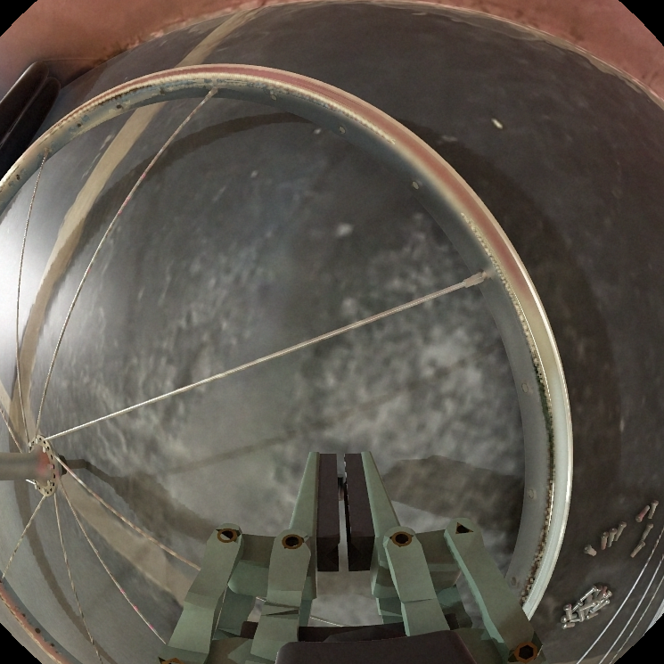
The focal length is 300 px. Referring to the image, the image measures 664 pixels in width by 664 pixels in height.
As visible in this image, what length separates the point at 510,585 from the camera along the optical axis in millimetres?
99

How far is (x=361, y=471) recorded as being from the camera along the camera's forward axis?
0.375ft

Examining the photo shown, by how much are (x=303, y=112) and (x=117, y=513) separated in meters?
0.260

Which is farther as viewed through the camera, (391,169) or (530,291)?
(391,169)

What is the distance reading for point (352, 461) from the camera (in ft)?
0.400

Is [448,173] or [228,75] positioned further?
[228,75]

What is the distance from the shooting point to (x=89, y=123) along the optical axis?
0.548ft

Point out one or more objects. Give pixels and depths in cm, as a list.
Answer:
- spoked bicycle wheel (424, 180): 12.1 cm

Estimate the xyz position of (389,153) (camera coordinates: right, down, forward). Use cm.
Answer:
(2.8, -8.6, 12.7)

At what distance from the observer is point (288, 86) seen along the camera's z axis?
0.130 metres

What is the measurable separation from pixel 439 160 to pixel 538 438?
0.429ft

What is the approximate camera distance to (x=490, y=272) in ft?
0.374

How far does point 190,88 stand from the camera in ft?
0.499

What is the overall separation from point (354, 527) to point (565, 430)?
9.5cm

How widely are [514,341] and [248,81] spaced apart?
20.6cm

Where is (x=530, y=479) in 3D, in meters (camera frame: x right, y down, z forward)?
(0.093, 0.069, 0.109)

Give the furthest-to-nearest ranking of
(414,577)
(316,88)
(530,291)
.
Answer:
(316,88), (530,291), (414,577)

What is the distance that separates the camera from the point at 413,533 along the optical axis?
7.4 cm
